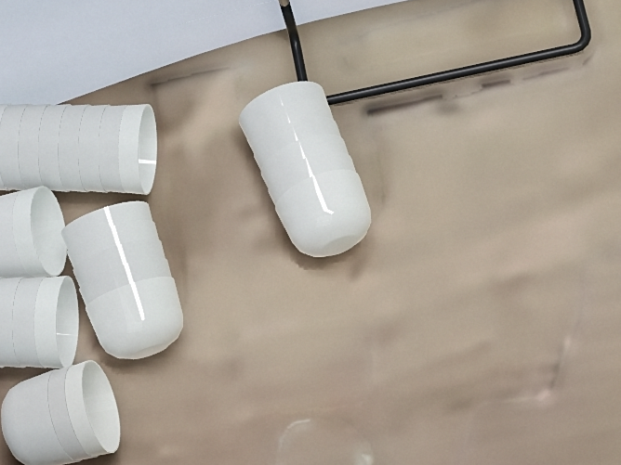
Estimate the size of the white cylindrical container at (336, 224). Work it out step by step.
Actual span ≈ 4.2 cm
Edge pixels: (288, 233), (365, 195)
Span in pixels = sqrt((365 - 288)^2 + (233 - 195)^2) = 86 px
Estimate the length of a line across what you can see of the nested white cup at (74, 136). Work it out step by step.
Actual span ≈ 4.3 cm
Edge pixels: (73, 191), (75, 105)
Span in pixels = sqrt((75 - 73)^2 + (191 - 105)^2) = 86 px
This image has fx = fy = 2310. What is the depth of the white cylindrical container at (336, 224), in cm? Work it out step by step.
Depth = focal length * actual span / span in pixels = 2310 * 4.2 / 86 = 112.8 cm
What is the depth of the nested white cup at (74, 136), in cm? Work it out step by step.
Depth = focal length * actual span / span in pixels = 2310 * 4.3 / 86 = 115.5 cm
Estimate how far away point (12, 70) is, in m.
1.163
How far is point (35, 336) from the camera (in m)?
1.111
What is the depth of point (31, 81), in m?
1.178
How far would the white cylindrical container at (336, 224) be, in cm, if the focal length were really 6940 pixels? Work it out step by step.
Depth = focal length * actual span / span in pixels = 6940 * 4.2 / 86 = 338.9 cm
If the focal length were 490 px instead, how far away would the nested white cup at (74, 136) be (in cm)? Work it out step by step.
Depth = focal length * actual span / span in pixels = 490 * 4.3 / 86 = 24.5 cm
